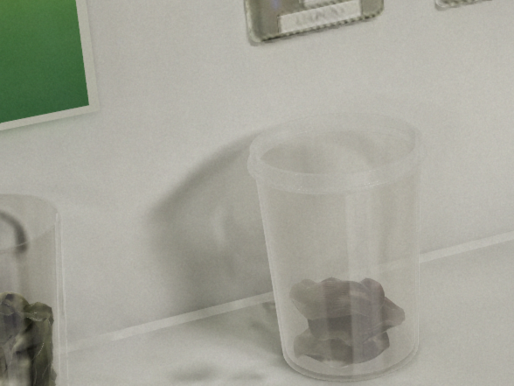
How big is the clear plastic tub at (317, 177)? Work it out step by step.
Actual size ≈ 15.5 cm
Opposite edges: (337, 112), (337, 380)
Size in pixels = 380 - 112 = 268 px
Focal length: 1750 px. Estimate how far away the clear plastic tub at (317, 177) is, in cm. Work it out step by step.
Distance from the camera = focal length · actual size / size in pixels = 1750 · 15.5 / 268 = 101.2 cm
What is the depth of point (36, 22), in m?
0.973
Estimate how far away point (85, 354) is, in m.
1.040
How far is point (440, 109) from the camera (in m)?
1.101
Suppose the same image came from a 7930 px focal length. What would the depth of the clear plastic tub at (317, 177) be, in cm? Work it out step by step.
Distance from the camera = focal length · actual size / size in pixels = 7930 · 15.5 / 268 = 458.6 cm
